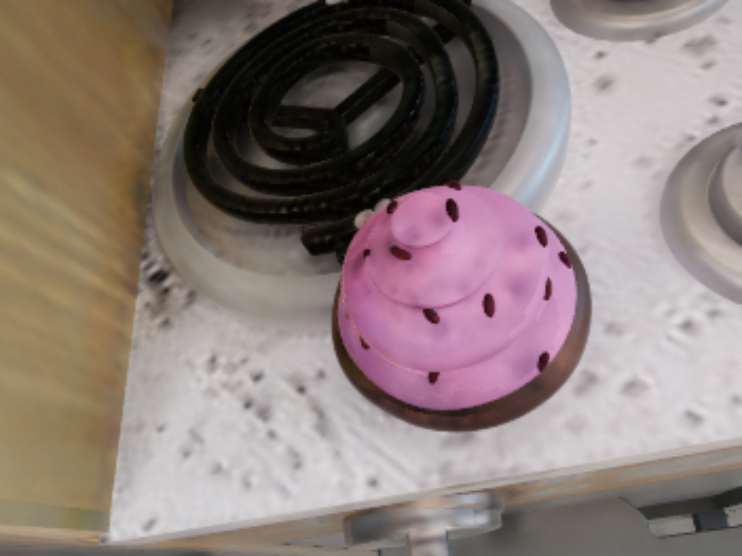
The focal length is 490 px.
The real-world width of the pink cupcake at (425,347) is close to 4.6 centimeters.
